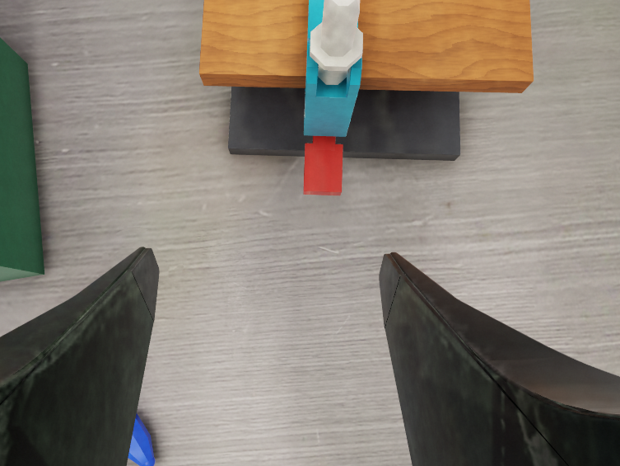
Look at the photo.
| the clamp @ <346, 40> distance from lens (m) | 0.21 |
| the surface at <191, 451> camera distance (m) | 0.36 |
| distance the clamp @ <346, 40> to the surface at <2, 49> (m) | 0.26 |
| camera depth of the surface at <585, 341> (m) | 0.37 |
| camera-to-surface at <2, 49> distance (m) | 0.36 |
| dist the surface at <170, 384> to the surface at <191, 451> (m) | 0.04 |
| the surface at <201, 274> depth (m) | 0.37 |
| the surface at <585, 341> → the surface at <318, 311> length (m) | 0.17 |
